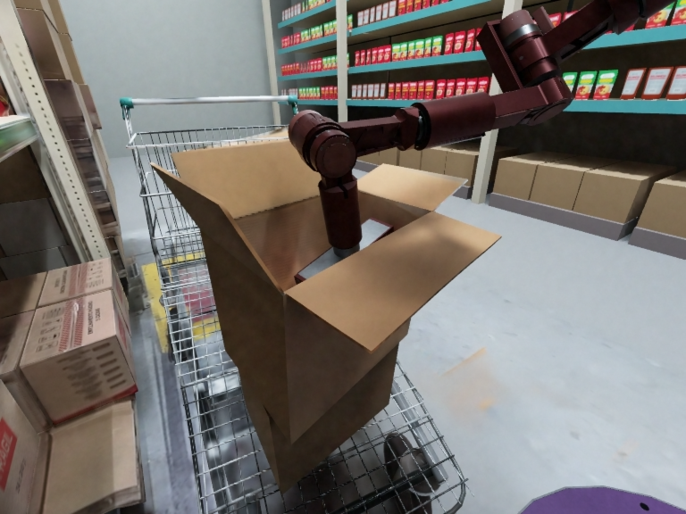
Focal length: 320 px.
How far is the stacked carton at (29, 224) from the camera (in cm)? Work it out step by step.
Physical span ≈ 22.3 cm
Endpoints: (25, 200), (35, 251)
Span in the image = √((35 - 25)² + (251 - 200)²) = 52 px
Distance from the camera = focal length × physical span / span in the image = 320 × 22.3 / 52 = 137.2 cm
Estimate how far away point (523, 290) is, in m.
1.697
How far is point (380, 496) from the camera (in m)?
0.586
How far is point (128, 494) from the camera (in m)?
0.755
